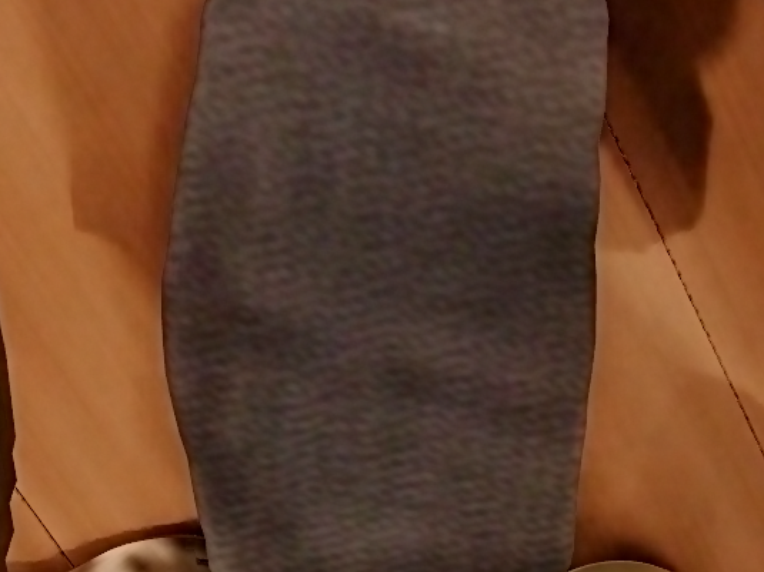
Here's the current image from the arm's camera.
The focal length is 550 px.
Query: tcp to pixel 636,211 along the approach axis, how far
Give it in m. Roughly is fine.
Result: About 0.04 m along the axis.
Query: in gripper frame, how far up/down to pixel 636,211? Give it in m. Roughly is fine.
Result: It's 0.01 m up in the gripper's frame.
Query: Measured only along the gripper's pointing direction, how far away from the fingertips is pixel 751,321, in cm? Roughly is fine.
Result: About 4 cm.
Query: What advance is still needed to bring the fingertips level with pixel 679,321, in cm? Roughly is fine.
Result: Something like 4 cm.
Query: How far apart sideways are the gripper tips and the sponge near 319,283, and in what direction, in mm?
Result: Probably 15 mm left.
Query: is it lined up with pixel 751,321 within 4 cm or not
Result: Nope.
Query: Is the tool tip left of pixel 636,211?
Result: Yep.
